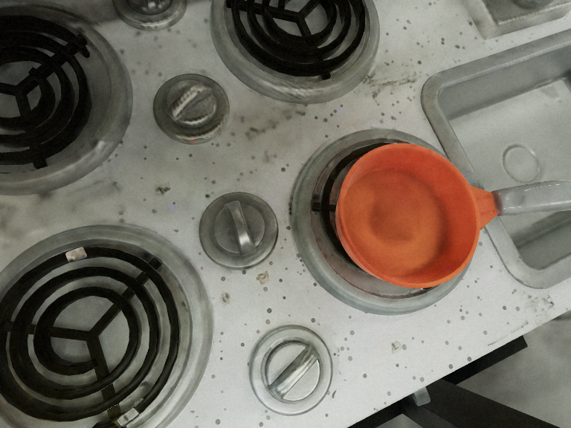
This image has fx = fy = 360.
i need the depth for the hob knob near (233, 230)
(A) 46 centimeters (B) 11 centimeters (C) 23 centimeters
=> (C) 23 centimeters
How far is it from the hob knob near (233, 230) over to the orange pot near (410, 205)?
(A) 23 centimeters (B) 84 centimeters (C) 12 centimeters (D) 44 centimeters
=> (C) 12 centimeters
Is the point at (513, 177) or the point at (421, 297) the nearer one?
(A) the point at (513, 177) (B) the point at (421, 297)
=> (B) the point at (421, 297)
